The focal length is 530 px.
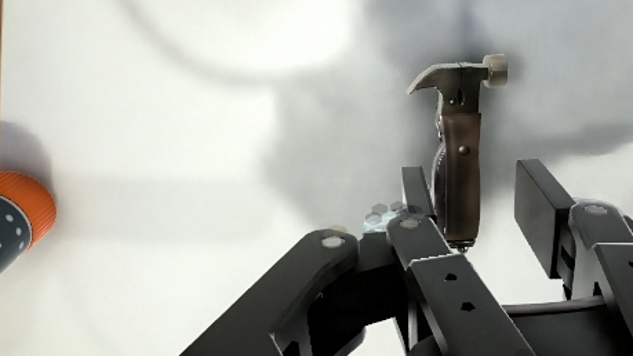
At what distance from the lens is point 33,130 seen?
0.20 m

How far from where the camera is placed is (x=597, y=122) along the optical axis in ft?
0.59

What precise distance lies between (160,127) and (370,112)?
0.07 m

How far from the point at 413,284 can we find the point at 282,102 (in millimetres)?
101

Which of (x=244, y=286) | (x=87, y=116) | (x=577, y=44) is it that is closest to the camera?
(x=577, y=44)

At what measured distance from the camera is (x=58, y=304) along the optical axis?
0.22 metres

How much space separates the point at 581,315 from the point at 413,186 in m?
0.07

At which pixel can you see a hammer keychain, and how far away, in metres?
[461,228], 0.185 metres

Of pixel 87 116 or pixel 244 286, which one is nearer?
pixel 87 116

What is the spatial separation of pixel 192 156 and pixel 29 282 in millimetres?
84

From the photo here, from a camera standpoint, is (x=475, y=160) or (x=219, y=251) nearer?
(x=475, y=160)

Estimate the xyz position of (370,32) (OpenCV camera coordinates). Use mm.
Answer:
(18, -48, 173)

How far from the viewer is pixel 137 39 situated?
0.590 feet

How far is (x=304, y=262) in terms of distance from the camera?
114 mm

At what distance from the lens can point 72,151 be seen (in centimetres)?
19.7

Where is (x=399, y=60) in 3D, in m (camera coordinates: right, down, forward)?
(0.028, -0.040, 0.176)

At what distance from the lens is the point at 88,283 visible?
219 millimetres

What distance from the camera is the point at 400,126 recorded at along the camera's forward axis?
7.29 inches
